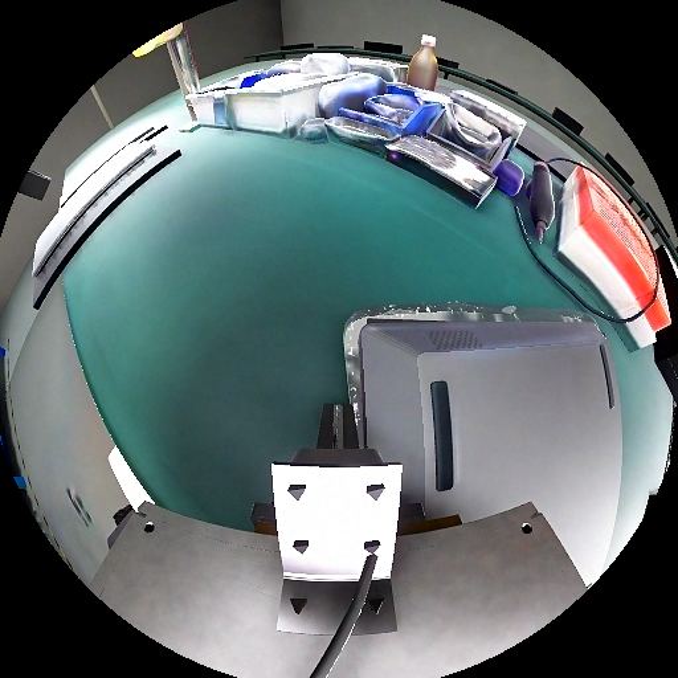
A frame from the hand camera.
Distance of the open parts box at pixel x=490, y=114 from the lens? 22.0 cm
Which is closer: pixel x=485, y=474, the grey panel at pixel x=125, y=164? pixel x=485, y=474
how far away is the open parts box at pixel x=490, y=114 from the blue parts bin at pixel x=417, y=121 14.8 cm
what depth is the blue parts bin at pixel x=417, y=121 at 23.8 cm
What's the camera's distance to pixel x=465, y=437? 11.6 cm
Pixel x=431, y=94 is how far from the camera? 22.1 cm
